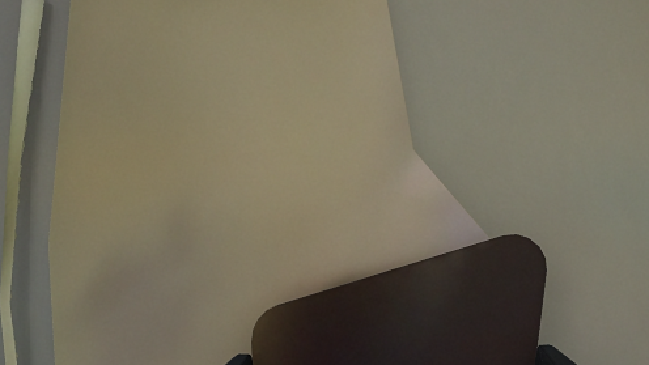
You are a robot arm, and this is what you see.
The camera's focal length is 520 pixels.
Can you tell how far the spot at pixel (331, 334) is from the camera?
11.8cm

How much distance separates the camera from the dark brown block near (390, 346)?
11.6cm

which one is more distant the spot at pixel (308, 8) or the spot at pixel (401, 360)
The spot at pixel (308, 8)

